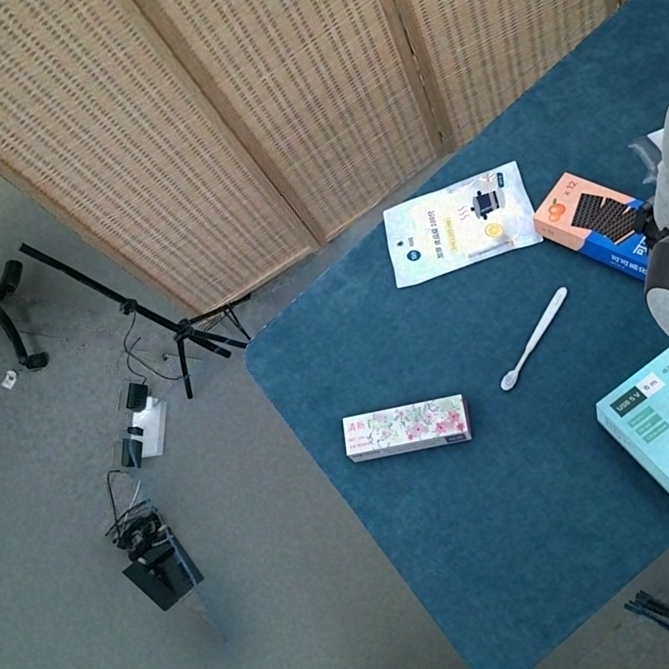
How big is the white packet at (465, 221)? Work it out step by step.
Real span: about 25.8 cm
Opposite edges: (388, 248), (529, 200)
Apparent span = sqrt((529 - 388)^2 + (248 - 200)^2) = 149 px
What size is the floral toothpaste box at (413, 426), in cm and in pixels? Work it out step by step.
Real span: about 20.1 cm
Opposite edges: (345, 440), (468, 416)
Apparent span = sqrt((468 - 345)^2 + (440 - 416)^2) = 125 px
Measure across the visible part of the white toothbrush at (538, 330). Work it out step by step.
Real span: about 19.5 cm
Opposite edges: (503, 389), (564, 287)
Apparent span = sqrt((564 - 503)^2 + (389 - 287)^2) = 119 px
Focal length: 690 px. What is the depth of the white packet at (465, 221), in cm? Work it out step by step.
Depth = focal length * real span / apparent span = 690 * 25.8 / 149 = 119.5 cm
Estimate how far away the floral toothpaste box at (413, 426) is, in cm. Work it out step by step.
Depth = focal length * real span / apparent span = 690 * 20.1 / 125 = 111.0 cm
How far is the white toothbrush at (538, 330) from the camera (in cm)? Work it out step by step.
Depth = focal length * real span / apparent span = 690 * 19.5 / 119 = 113.1 cm
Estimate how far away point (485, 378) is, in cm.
110.6
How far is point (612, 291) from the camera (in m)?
1.086
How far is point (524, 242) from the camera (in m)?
1.165
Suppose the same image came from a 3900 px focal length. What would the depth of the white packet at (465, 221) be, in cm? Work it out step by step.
Depth = focal length * real span / apparent span = 3900 * 25.8 / 149 = 675.3 cm
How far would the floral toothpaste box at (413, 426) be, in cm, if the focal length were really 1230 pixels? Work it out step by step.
Depth = focal length * real span / apparent span = 1230 * 20.1 / 125 = 197.8 cm
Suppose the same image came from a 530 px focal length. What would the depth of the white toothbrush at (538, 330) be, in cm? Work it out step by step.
Depth = focal length * real span / apparent span = 530 * 19.5 / 119 = 86.8 cm
